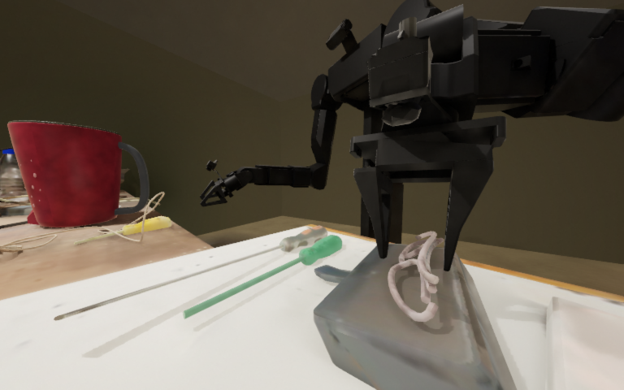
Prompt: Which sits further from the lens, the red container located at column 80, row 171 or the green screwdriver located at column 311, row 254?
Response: The red container.

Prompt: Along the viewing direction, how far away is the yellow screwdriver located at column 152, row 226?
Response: About 38.9cm.

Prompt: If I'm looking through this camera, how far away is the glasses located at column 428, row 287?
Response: About 10.2cm.

